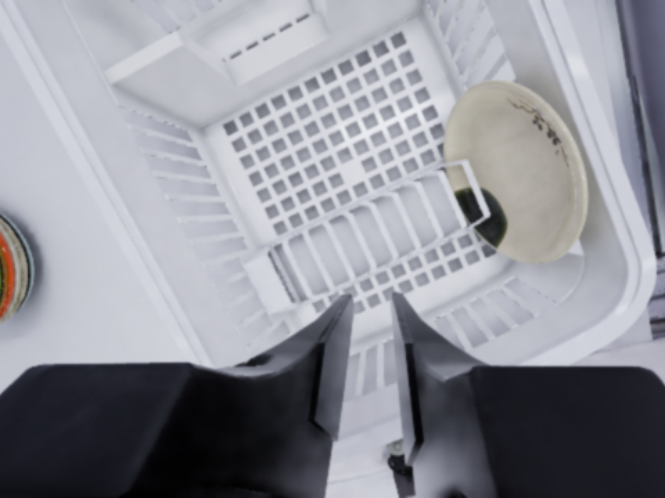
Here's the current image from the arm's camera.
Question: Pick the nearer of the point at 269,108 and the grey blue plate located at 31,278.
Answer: point at 269,108

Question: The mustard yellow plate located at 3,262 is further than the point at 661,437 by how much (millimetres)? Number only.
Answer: 350

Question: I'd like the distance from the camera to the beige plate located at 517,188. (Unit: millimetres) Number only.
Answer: 223

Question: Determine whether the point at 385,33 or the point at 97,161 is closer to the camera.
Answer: point at 97,161

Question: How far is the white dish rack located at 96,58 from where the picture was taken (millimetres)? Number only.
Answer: 257

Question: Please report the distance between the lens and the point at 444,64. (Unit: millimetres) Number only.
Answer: 285

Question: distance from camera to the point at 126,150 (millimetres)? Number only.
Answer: 244

